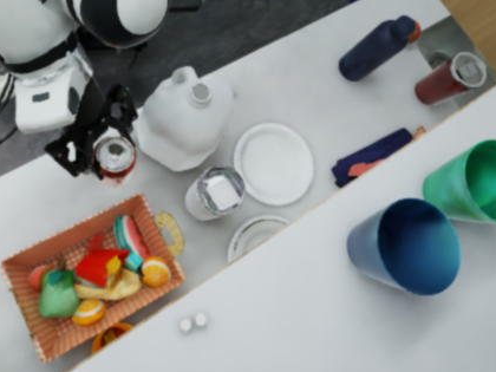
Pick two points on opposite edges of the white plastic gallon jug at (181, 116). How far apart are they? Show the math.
Real size ≈ 14.4 cm
Edges: (149, 97), (220, 139)
Apparent size = √((220 − 149)² + (139 − 97)²) = 82 px
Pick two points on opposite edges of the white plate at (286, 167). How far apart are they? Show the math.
Real size ≈ 17.8 cm
Edges: (244, 134), (303, 193)
Apparent size = √((303 − 244)² + (193 − 134)²) = 83 px
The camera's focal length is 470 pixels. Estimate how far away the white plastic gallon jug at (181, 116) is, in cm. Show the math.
Distance = focal length × real size ÷ apparent size = 470 × 14.4 ÷ 82 = 82.5 cm
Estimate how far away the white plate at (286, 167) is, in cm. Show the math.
Distance = focal length × real size ÷ apparent size = 470 × 17.8 ÷ 83 = 100.8 cm
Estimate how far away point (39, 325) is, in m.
0.786
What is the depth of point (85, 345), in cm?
85.2
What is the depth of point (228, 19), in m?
2.126
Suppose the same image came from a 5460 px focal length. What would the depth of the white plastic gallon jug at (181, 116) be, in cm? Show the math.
Distance = focal length × real size ÷ apparent size = 5460 × 14.4 ÷ 82 = 958.8 cm
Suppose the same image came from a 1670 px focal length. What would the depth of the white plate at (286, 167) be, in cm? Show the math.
Distance = focal length × real size ÷ apparent size = 1670 × 17.8 ÷ 83 = 358.1 cm
